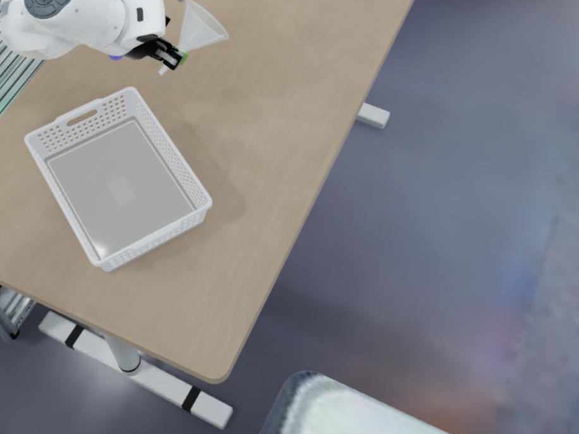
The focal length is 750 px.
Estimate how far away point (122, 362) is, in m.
1.759
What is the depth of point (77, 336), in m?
1.902
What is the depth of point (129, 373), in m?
1.823
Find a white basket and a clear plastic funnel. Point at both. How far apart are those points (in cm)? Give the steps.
White basket: at (121, 159), depth ≈ 136.4 cm
Clear plastic funnel: at (204, 26), depth ≈ 129.5 cm
Offset across the image ≈ 27.5 cm
Depth offset = 136.4 - 129.5 = 6.9 cm
Total distance = sqrt(offset across the image^2 + depth offset^2) = sqrt(27.5^2 + 6.9^2) = 28.4 cm
